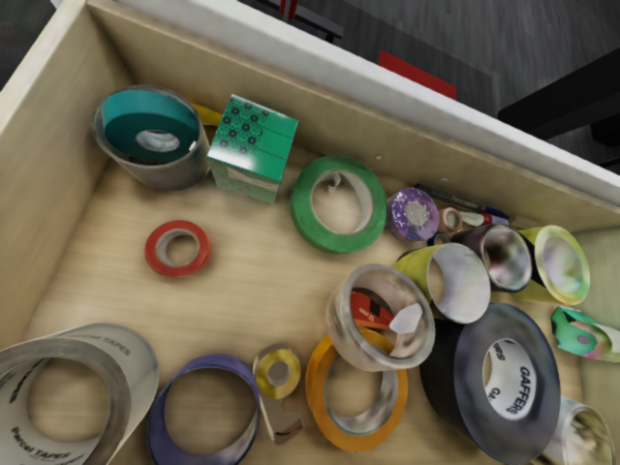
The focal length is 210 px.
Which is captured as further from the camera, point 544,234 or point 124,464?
point 544,234

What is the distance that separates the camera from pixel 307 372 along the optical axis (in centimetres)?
21.7

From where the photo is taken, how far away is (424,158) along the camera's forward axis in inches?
9.97

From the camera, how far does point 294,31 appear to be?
173 millimetres

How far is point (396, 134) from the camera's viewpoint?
225 mm

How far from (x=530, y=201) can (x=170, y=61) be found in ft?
1.536

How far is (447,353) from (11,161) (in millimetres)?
393

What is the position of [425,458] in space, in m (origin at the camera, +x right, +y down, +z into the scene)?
(0.130, 0.254, 0.237)

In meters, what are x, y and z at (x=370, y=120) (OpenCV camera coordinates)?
(0.061, -0.113, 0.214)

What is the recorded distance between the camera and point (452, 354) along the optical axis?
0.723ft

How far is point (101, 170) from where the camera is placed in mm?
208

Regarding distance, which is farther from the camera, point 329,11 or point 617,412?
point 329,11

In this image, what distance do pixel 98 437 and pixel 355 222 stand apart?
0.307 meters

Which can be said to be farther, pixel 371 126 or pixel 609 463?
pixel 609 463

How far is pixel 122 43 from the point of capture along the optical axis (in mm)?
182

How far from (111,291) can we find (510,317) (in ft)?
1.384

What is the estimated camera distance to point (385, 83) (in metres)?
0.188

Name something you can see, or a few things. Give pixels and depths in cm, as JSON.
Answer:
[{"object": "orange tape roll", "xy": [325, 354], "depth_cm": 20.7}, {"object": "small red tape roll", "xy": [159, 244], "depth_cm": 19.3}, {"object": "purple tape", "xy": [418, 212], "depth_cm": 27.6}, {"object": "teal tape roll", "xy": [125, 121], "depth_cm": 16.4}, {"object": "blue tape roll", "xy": [158, 450], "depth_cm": 16.4}]
